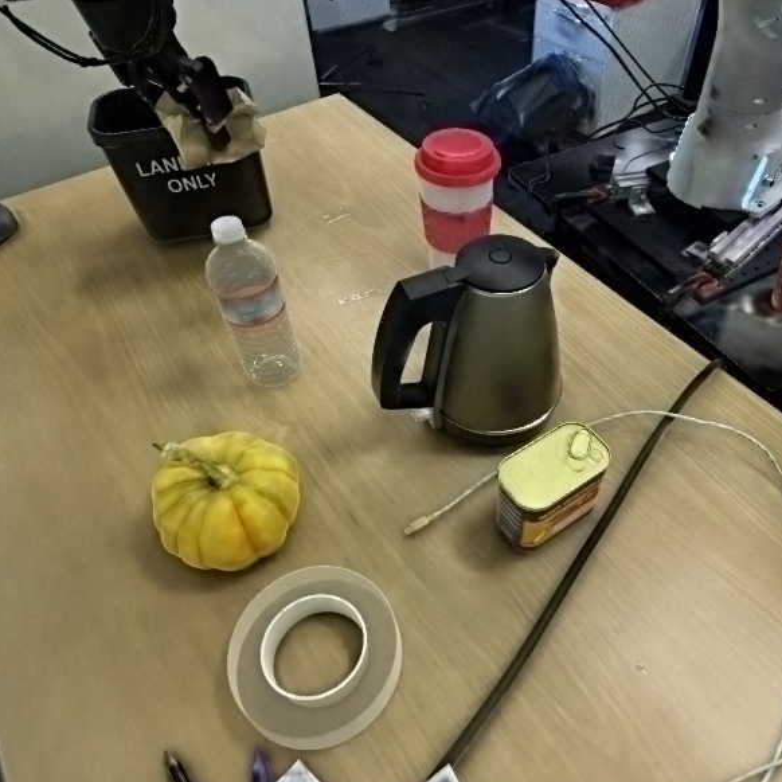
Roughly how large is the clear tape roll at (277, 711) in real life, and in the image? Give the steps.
True span: about 13.5 cm
Edges: (255, 596), (376, 717)
Apparent span = sqrt((376 - 255)^2 + (717 - 596)^2) = 171 px
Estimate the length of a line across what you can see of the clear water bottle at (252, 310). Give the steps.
True span: about 6.3 cm
Edges: (223, 319), (286, 301)
Apparent span = sqrt((286 - 223)^2 + (319 - 301)^2) = 66 px
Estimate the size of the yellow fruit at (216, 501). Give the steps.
True span: about 11.8 cm
Edges: (153, 501), (298, 501)
Apparent span = 298 - 153 = 145 px
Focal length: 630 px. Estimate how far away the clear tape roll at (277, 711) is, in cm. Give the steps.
Depth = focal length * true span / apparent span = 630 * 13.5 / 171 = 49.7 cm
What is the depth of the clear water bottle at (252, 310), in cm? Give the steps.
Depth = focal length * true span / apparent span = 630 * 6.3 / 66 = 60.1 cm
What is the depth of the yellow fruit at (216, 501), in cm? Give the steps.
Depth = focal length * true span / apparent span = 630 * 11.8 / 145 = 51.3 cm
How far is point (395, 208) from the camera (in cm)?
92.0
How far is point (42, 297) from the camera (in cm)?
79.3
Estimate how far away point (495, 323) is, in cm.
53.7
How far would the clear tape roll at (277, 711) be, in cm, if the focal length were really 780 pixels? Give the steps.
Depth = focal length * true span / apparent span = 780 * 13.5 / 171 = 61.6 cm
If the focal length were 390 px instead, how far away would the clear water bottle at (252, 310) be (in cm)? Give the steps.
Depth = focal length * true span / apparent span = 390 * 6.3 / 66 = 37.2 cm
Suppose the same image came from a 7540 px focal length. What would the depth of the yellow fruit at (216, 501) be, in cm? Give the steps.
Depth = focal length * true span / apparent span = 7540 * 11.8 / 145 = 613.6 cm
